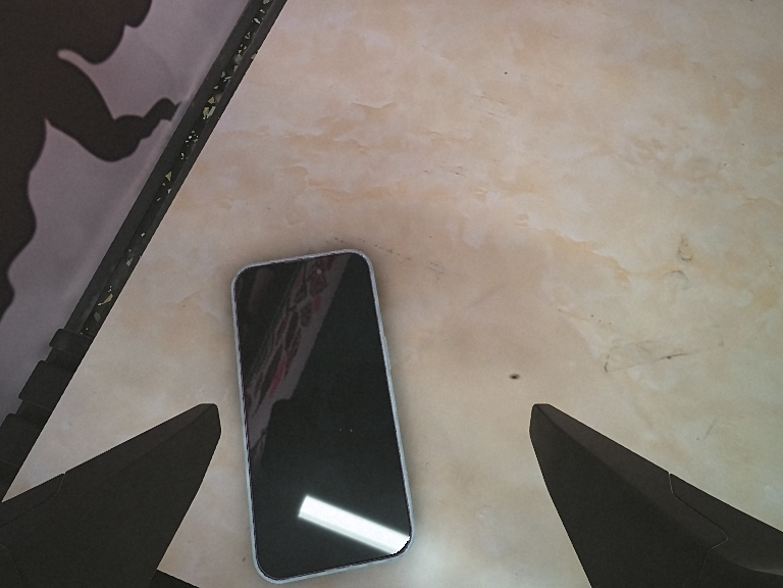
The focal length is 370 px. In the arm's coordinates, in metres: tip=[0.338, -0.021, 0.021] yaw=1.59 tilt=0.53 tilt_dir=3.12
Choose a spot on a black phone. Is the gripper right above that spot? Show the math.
Black phone: pixel (351, 500)
Going straight down, the gripper lands at: (378, 404)
Gap right in the picture ≈ -0.012 m
Gap up in the picture ≈ -0.042 m
Picture right, in the arm's axes = (cos(yaw), sin(yaw)) = (cos(1.59), sin(1.59)) = (-0.019, 1.000)
Picture up, in the arm's axes = (-sin(yaw), cos(yaw)) = (-1.000, -0.019)
Move = gap right · picture right + gap up · picture up = -0.012 · (-0.019, 1.000) + (-0.042) · (-1.000, -0.019) = (0.042, -0.011) m
New position = tip + move = (0.338, -0.021) + (0.042, -0.011) = (0.380, -0.032) m
Length of the move = √(0.042² + (-0.011)²) = 0.043 m
Lined up (within 0.02 m)? 0.043 ≥ 0.02, so no
